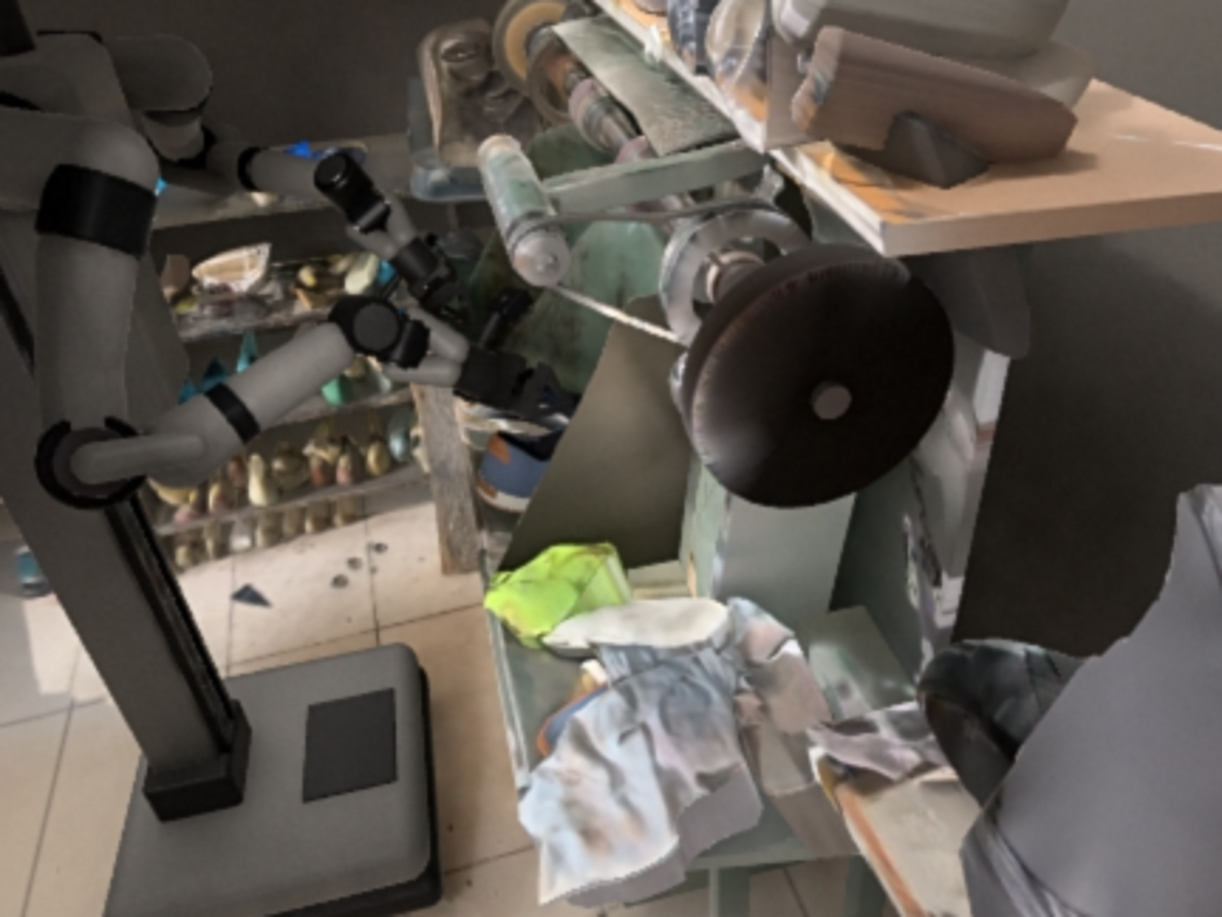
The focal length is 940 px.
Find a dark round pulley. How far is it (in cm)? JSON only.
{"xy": [773, 462], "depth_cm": 66.6}
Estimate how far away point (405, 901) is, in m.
1.469
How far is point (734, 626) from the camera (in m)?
0.996
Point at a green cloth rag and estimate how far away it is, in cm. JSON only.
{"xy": [533, 612], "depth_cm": 103.8}
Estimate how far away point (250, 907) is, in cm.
139.6
